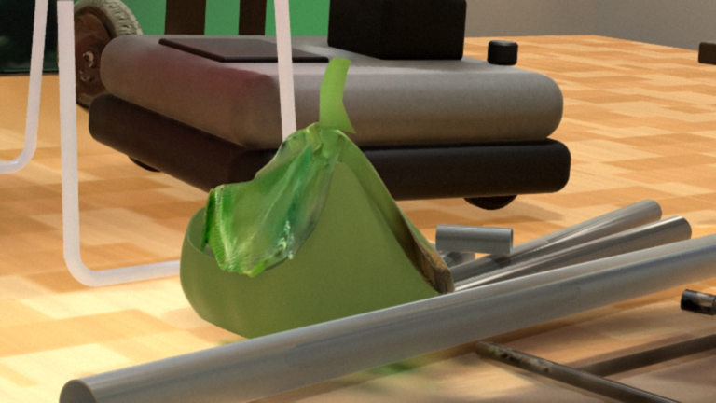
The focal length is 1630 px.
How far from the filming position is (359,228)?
1465 millimetres

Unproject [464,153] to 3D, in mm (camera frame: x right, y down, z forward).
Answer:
(132, -59, 2018)

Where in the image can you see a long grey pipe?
[601,283]

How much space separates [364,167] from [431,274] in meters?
0.119

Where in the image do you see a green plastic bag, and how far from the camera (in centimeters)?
(317, 166), 147.8 centimeters

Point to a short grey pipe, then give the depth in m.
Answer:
[468, 243], 1.727 m

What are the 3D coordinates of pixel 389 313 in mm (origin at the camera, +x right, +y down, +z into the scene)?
(27, 98, 1429)

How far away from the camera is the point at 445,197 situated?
79.67 inches

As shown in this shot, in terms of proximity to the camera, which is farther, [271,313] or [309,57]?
[309,57]

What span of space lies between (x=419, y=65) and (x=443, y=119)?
0.121 metres

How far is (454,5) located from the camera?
7.077 feet

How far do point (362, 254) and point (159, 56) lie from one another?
715 mm

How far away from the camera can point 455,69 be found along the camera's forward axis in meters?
2.071

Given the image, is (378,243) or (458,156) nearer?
(378,243)

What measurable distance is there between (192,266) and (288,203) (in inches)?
5.01

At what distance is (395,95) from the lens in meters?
1.958

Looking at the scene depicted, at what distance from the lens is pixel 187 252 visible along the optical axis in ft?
5.038

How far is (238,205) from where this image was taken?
1.511m

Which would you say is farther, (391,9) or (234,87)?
(391,9)

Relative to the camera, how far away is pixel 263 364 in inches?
51.12
